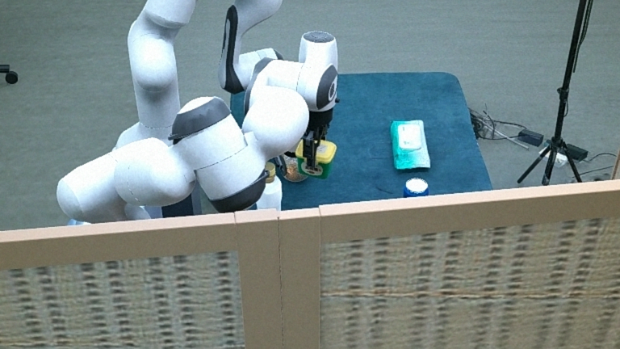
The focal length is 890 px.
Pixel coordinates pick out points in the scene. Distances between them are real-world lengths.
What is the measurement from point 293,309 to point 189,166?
2.477ft

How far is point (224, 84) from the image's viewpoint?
7.771 feet

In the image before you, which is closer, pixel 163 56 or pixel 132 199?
pixel 132 199

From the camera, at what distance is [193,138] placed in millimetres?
1561

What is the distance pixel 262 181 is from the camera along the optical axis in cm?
161.4

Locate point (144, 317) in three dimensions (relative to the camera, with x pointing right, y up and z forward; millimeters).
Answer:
(-162, -140, 876)

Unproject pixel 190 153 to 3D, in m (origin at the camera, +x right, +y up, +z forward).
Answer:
(-0.211, 0.038, 1.573)

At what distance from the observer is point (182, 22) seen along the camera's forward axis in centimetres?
214.6

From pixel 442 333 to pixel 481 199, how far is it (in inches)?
7.53

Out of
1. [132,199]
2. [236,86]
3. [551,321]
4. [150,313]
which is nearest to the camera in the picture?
[150,313]

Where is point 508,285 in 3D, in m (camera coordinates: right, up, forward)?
(0.203, -0.113, 0.910)

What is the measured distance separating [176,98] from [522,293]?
59.69 inches

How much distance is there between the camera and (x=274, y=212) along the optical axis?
0.808 m

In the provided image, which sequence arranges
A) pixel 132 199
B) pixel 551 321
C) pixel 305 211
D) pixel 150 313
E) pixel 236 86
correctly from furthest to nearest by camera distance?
pixel 236 86 → pixel 132 199 → pixel 551 321 → pixel 150 313 → pixel 305 211

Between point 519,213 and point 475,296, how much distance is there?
12.3 centimetres

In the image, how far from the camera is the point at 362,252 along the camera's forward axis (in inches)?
33.69

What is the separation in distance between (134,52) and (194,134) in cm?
68.4

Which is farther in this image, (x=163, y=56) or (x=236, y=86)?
(x=236, y=86)

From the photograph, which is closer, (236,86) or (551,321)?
(551,321)

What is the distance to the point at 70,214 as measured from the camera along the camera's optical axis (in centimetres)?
177.2

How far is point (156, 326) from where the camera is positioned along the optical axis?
88.6cm

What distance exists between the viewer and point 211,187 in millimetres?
1585

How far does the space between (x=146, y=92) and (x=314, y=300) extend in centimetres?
143.3
